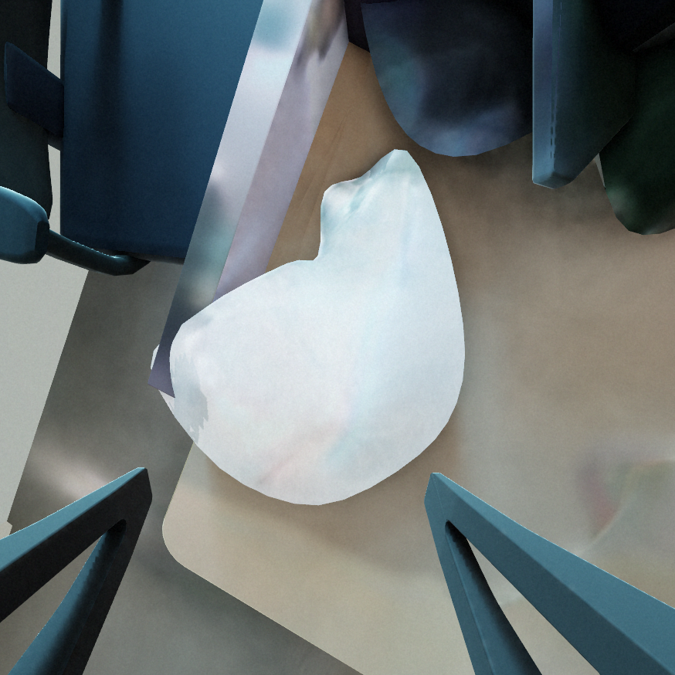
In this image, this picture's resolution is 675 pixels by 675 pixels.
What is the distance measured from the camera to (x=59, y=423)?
46.35 inches

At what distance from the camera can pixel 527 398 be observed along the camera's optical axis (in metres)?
0.231

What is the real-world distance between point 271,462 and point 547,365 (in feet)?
0.681

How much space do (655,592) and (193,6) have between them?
80.6 centimetres

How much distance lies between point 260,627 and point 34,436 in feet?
4.163

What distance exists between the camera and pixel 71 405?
116.2cm

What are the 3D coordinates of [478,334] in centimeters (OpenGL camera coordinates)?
(10.3, 0.1, -23.2)

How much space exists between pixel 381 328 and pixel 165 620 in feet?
5.784

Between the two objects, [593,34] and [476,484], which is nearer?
[593,34]

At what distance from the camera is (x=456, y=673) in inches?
9.86

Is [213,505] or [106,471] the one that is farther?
[106,471]

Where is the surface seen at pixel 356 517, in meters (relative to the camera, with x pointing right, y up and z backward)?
(0.015, -0.159, -0.254)

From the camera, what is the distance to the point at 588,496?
0.229 metres

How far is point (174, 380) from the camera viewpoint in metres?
0.199

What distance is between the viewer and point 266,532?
26.6cm

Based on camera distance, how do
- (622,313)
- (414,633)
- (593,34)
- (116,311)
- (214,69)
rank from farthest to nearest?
(116,311)
(214,69)
(414,633)
(622,313)
(593,34)

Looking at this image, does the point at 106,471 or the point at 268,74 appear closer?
the point at 268,74

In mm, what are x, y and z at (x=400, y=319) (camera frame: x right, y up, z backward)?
(37, 10, -185)

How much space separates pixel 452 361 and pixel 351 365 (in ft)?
0.216

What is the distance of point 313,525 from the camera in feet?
0.852

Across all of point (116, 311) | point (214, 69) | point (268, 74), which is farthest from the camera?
point (116, 311)

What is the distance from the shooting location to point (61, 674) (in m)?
0.057

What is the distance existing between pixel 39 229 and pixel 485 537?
0.417 meters
